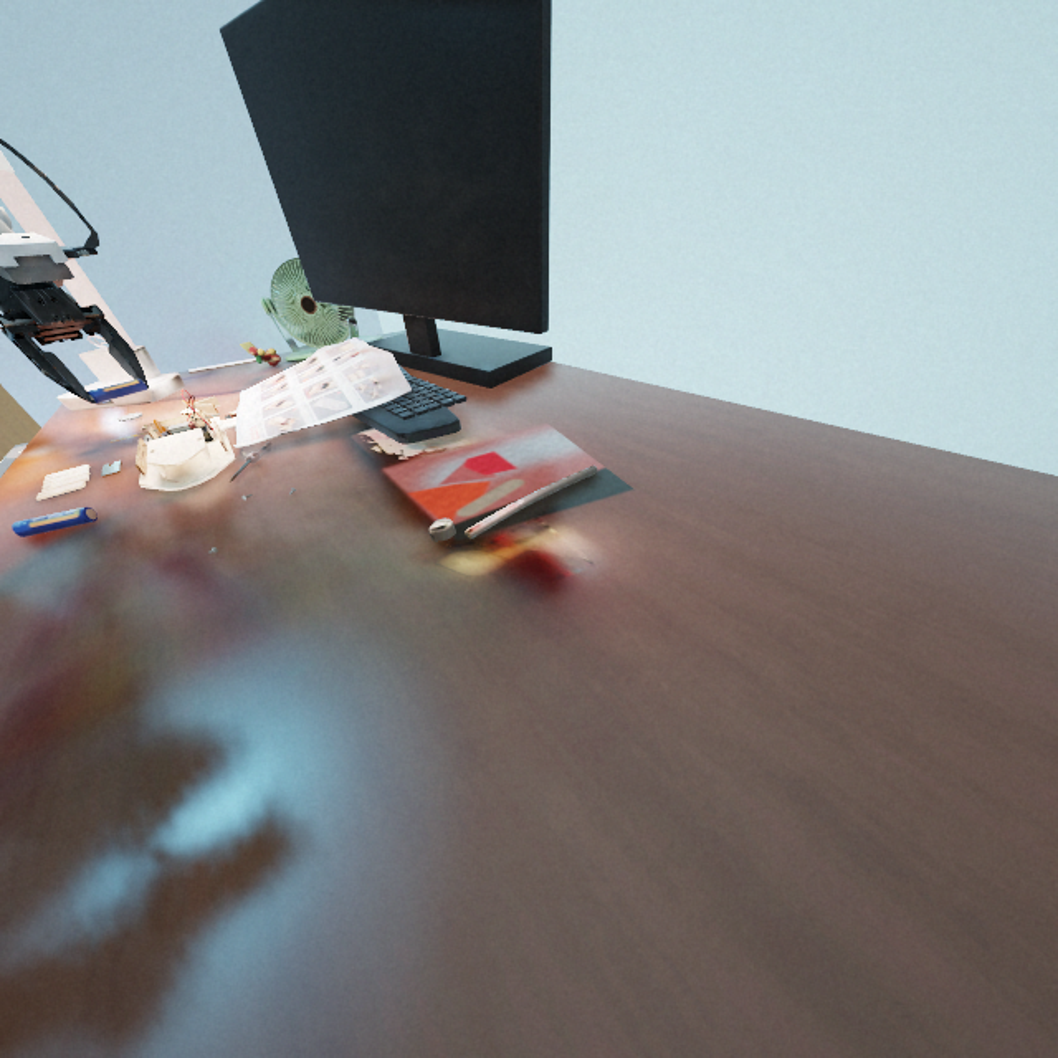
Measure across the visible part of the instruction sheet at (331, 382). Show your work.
True size ≈ 23.5 cm
Edge pixels: (236, 414), (396, 361)
Size in pixels = sqrt((396 - 236)^2 + (414 - 361)^2) = 169 px
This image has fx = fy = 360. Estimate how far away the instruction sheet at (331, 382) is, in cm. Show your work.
Distance = focal length * true size / size in pixels = 360 * 23.5 / 169 = 50.1 cm
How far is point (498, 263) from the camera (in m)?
0.42
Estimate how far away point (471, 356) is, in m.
0.60
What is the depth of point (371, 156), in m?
0.44
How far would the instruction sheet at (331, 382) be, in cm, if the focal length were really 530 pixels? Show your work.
Distance = focal length * true size / size in pixels = 530 * 23.5 / 169 = 73.7 cm
